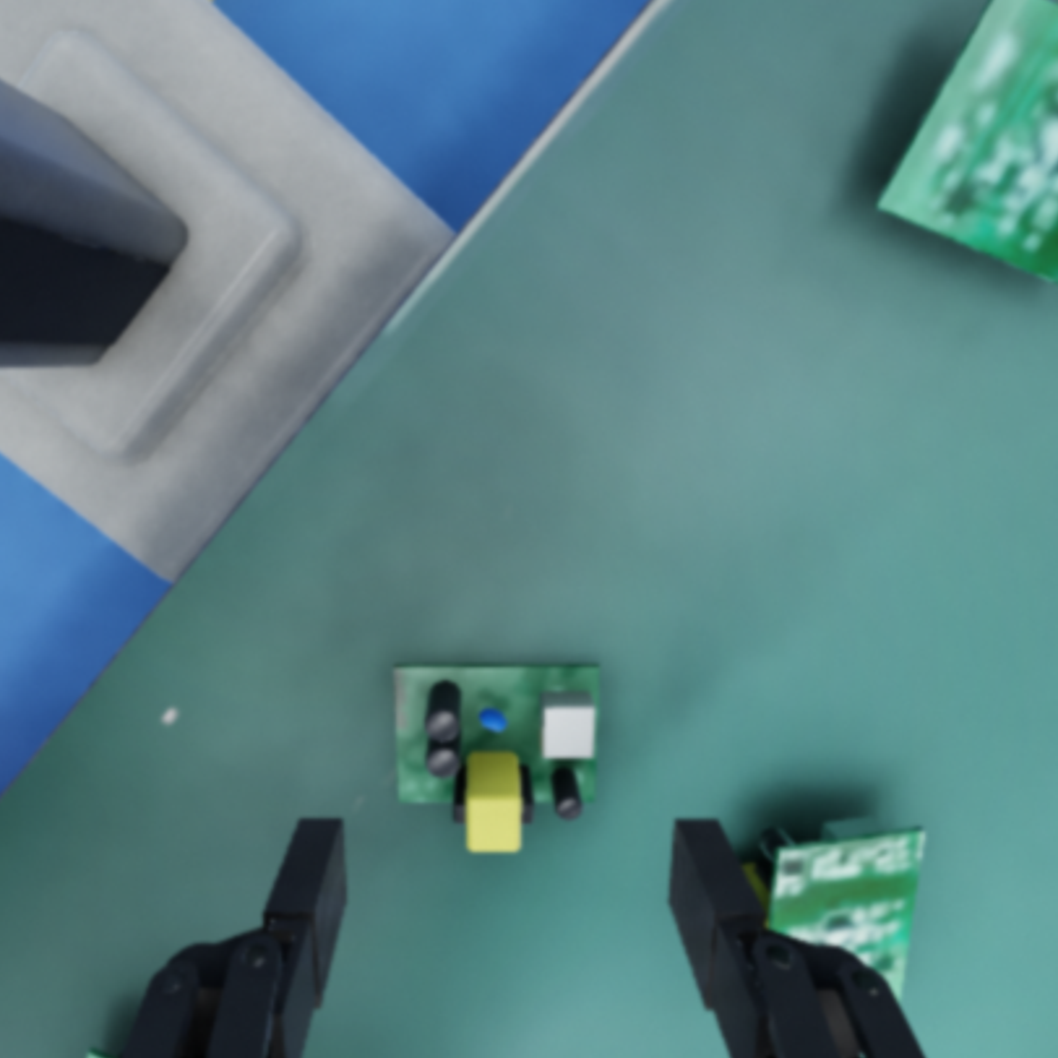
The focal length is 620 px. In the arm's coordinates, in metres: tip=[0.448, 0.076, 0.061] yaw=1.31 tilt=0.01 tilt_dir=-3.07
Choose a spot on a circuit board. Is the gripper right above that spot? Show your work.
Circuit board: at (527, 757)
Going straight down, the gripper lands at: (502, 745)
Error right in the image: about 0.007 m
Error up in the image: about -0.003 m
Image right, in the arm's axes = (cos(yaw), sin(yaw)) = (cos(1.31), sin(1.31)) = (0.258, 0.966)
Image up, in the arm's axes = (-sin(yaw), cos(yaw)) = (-0.966, 0.258)
Move = error right * image right + error up * image up = 0.007 * (0.258, 0.966) + (-0.003) * (-0.966, 0.258) = (0.005, 0.006) m
Target = tip + move = (0.448, 0.076) + (0.005, 0.006) = (0.453, 0.082) m
Distance to move = sqrt(0.005^2 + 0.006^2) = 0.008 m
Lined up (within 0.02 m)? 0.008 < 0.02, so yes
